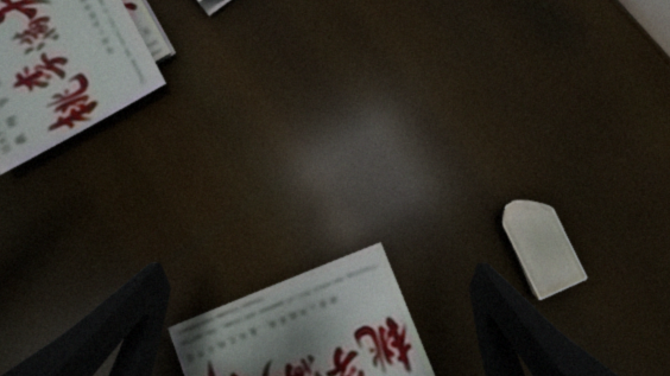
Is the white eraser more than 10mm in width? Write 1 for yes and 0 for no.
1
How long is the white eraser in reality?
Approx. 45mm
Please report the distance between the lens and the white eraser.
Approx. 185mm
